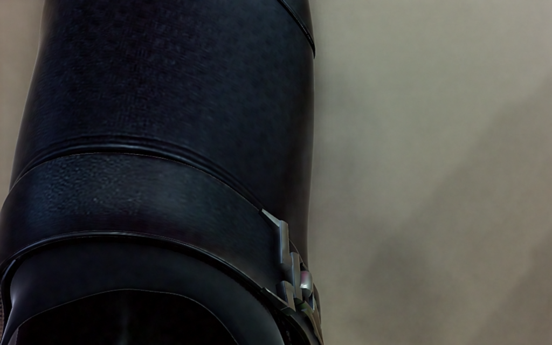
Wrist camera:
What is the distance between the spot at (338, 259) and the spot at (460, 187), measured point to point? In inches, please. 2.2
Of the spot at (277, 131) and the spot at (221, 285), which is a longer way from the camera? spot at (277, 131)
What is the distance between the camera and the spot at (63, 47)? In inches, please. 6.0
For this image, is the spot at (338, 259) less than 13 inches away from the camera? Reply YES or NO. YES.
The spot at (523, 9) — depth? In inches, please. 9.4
Between the spot at (63, 47) and the spot at (441, 259), what's the distance? In inches, please. 6.1
